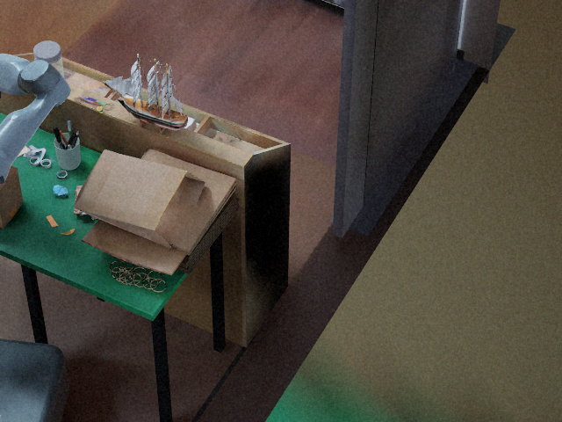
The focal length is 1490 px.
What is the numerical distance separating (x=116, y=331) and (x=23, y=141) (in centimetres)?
140.1

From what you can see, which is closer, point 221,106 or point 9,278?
point 9,278

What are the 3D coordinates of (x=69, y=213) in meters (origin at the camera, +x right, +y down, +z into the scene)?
(-0.657, 0.007, 4.626)

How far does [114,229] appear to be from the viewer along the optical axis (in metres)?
4.471

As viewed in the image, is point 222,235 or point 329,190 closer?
point 222,235

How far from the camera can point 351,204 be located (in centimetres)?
547.1

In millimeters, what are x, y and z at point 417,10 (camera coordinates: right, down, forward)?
(491, -719, 5349)

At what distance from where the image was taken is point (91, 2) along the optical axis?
6416mm

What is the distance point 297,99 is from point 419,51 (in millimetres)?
655

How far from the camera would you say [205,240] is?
4.480 meters

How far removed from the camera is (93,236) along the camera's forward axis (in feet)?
14.607

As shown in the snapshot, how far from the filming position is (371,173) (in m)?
5.560

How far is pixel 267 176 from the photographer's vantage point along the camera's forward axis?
15.549 feet

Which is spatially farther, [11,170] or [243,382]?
[243,382]

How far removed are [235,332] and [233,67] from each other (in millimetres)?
1418

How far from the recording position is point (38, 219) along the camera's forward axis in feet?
15.114

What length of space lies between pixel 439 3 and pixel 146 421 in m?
1.911
